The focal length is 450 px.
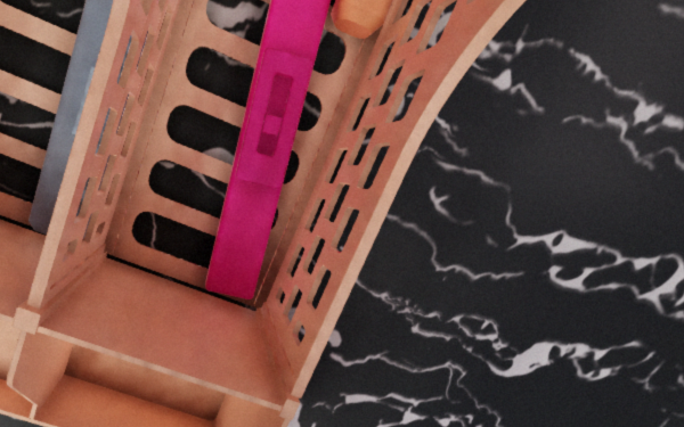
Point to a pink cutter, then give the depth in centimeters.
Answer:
(290, 16), 18.4 centimeters

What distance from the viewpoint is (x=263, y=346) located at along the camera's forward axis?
16.7 centimetres

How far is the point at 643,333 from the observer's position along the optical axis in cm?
27.3

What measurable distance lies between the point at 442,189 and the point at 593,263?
0.292 ft

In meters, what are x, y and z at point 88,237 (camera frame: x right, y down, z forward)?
(-0.095, 0.009, 0.147)

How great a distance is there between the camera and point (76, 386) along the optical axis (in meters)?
0.178

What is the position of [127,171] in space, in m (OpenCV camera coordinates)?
(-0.095, -0.017, 0.180)

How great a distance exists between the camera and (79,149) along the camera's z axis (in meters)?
0.104

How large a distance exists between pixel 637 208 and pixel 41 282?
267 mm

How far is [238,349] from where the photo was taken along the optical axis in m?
0.153

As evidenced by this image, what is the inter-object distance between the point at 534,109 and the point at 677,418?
0.644 feet

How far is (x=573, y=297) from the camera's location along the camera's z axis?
258mm

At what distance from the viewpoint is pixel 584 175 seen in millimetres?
250

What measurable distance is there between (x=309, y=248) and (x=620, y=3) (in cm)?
17.3

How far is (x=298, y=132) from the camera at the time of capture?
0.203 meters
